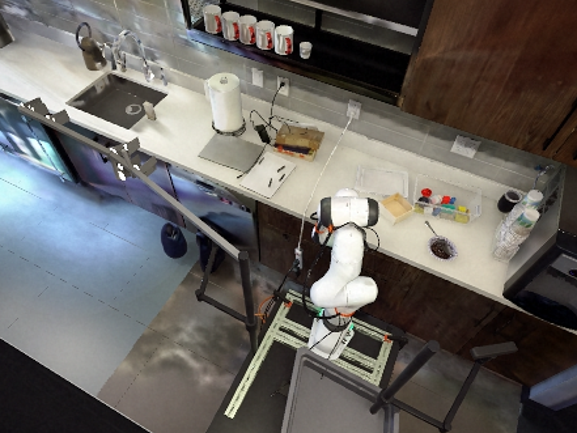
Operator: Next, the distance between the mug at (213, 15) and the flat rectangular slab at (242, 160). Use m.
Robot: I'd say 0.76 meters.
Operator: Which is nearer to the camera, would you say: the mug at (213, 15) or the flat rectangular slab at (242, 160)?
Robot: The mug is in front.
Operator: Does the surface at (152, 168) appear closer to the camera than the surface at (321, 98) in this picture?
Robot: yes
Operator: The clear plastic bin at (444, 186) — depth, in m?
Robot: The clear plastic bin at (444, 186) sits about 2.16 meters away.
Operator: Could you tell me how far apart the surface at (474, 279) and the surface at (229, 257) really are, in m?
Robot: 1.67 meters
